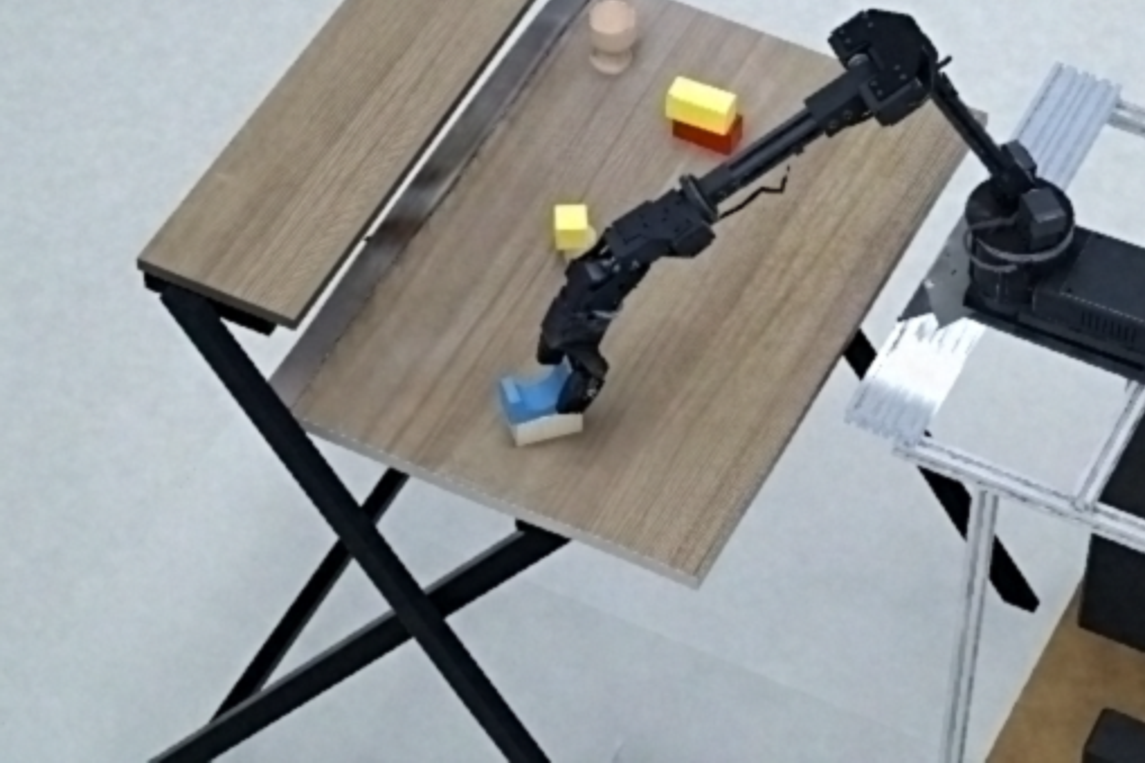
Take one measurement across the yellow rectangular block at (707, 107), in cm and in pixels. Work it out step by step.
True span: about 6.7 cm
Edge pixels: (667, 94), (735, 117)
Span in pixels = sqrt((735 - 667)^2 + (117 - 94)^2) = 72 px
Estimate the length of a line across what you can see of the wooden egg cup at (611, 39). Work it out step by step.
True span: about 7.1 cm
Edge pixels: (611, 0), (611, 73)
Span in pixels = 73 - 0 = 73 px
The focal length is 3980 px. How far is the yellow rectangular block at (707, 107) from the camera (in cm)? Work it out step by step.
Distance from the camera = focal length * true span / span in pixels = 3980 * 6.7 / 72 = 370.4 cm
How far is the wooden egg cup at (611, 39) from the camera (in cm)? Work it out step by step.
Distance from the camera = focal length * true span / span in pixels = 3980 * 7.1 / 73 = 387.1 cm
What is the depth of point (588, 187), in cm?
373.8
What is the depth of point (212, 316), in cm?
346.3
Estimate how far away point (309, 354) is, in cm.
357.1
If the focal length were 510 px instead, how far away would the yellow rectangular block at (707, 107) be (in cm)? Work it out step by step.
Distance from the camera = focal length * true span / span in pixels = 510 * 6.7 / 72 = 47.5 cm
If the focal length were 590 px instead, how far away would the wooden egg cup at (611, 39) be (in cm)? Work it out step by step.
Distance from the camera = focal length * true span / span in pixels = 590 * 7.1 / 73 = 57.4 cm
